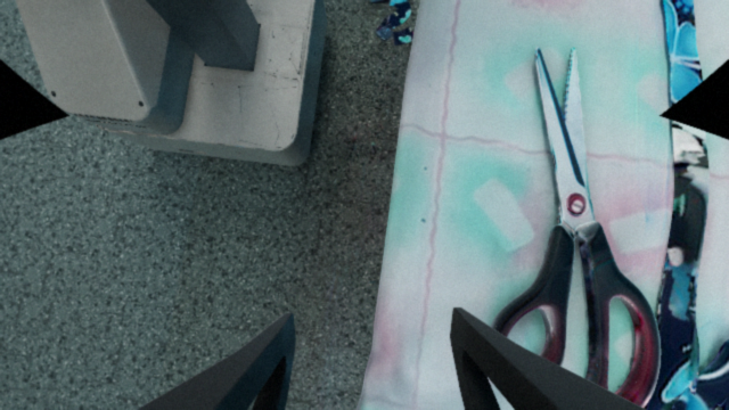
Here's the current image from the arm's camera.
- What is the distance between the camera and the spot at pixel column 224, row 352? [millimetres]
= 1003
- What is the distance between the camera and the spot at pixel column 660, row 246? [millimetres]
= 190
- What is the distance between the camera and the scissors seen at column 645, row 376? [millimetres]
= 175
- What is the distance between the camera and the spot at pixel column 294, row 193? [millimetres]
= 1040
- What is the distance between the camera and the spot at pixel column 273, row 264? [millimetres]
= 1023
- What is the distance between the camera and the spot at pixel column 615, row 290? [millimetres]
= 178
